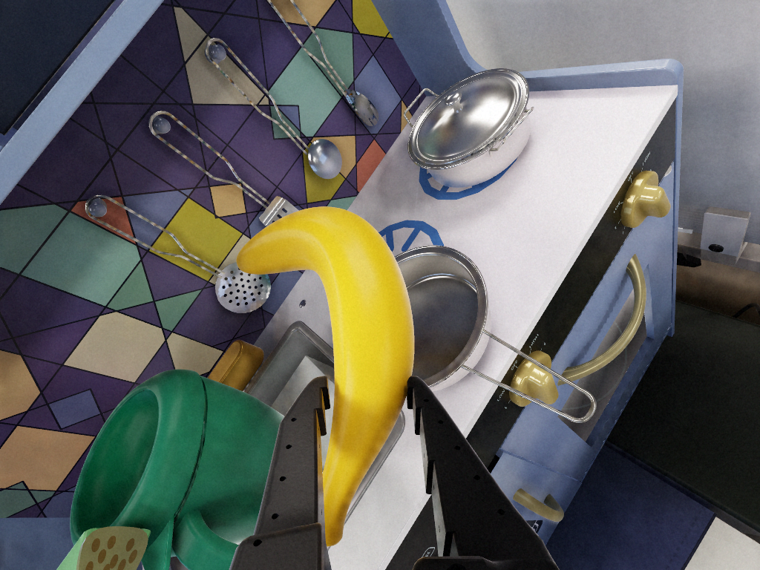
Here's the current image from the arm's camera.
### Distance and direction, both horizontal and vertical, from the gripper's aim to the silver pot lid at [470, 113], in m? Number only. Use signs: + is right and down.
(+0.07, -0.07)

### How far must the end effector move forward until its tips are level with the silver slotted spatula at [266, 217], in m? Number only.
0.20

### lateral offset of the silver slotted spatula at [266, 217] from the gripper fingers, in m? Number only. Positive means right.
-0.09

### The silver utensil at [356, 97]: left or right of the hand?
left

### Which way is the silver open pan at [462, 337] from the fingertips, left or right, and how far, in m? Number only. Use signs: + is right.
+0.06

### Along the line the hand is pointing, how far ahead of the fingertips does the silver pot lid at [470, 113] lie, in m? Number only.
0.20

### How far does the TCP still need to travel forward to reach the level of the silver utensil at [356, 97], in m? Number only.
0.27

### What is the projected distance from the fingertips to the silver open pan along the approach direction, in m? Number only.
0.08

